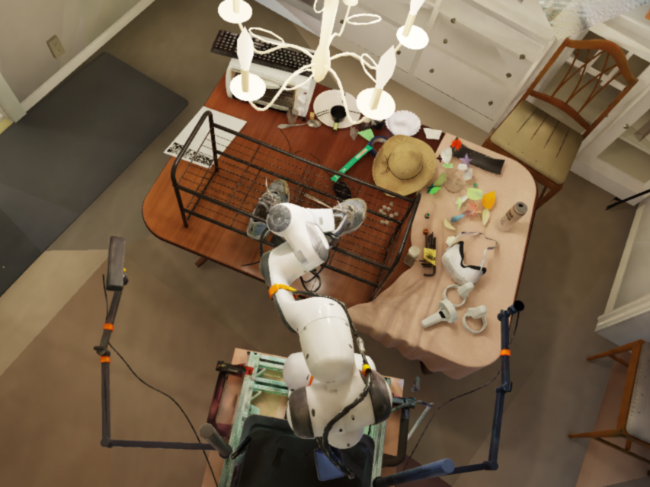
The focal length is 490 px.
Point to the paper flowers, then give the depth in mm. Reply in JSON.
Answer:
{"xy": [475, 195], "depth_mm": 2068}

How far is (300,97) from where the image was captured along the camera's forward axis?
210.7 centimetres

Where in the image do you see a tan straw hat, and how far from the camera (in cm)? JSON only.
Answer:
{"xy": [401, 174], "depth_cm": 208.3}

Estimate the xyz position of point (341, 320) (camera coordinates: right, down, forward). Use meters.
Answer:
(0.035, 0.161, 1.028)

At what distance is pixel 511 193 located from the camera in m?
2.229

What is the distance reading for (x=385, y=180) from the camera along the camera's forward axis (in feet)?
6.963

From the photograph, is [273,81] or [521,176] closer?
[273,81]

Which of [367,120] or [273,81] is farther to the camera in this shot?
[367,120]

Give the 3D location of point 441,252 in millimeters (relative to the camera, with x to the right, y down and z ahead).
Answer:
(486, 37, 2048)

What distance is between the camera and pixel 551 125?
283.7 centimetres

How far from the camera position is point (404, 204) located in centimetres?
213.3

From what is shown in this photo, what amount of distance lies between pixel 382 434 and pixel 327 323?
2.611ft

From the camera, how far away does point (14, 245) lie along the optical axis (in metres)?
2.628

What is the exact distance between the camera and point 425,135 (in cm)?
230.2

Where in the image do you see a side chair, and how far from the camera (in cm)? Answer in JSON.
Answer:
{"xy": [517, 134], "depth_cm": 277.9}

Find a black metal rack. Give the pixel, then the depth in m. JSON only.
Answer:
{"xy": [174, 167], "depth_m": 1.598}

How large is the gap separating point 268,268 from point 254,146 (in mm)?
1065

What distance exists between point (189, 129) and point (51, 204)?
1147mm

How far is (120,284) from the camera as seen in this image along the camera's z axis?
1390 mm

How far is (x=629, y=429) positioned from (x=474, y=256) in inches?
42.20

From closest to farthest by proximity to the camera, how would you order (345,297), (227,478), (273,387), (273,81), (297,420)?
(297,420)
(227,478)
(273,387)
(345,297)
(273,81)
